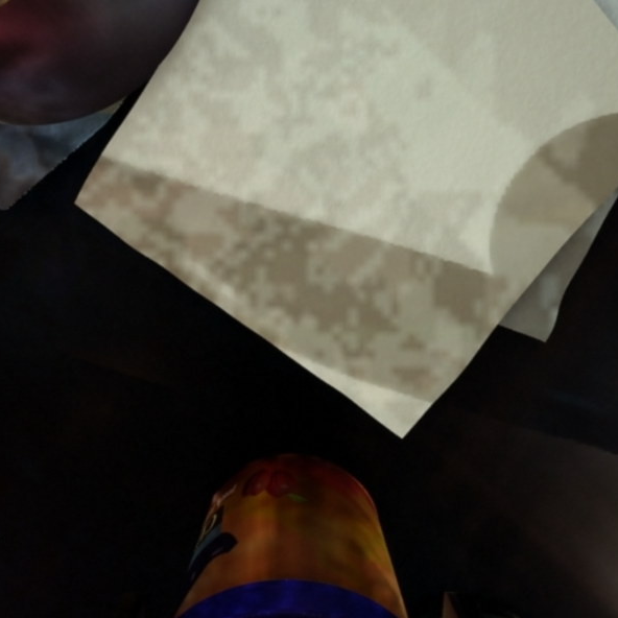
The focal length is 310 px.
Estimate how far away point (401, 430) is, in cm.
13.9
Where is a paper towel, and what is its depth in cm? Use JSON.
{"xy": [306, 215], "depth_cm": 12.1}
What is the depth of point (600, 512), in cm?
15.0
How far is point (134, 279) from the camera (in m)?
0.13
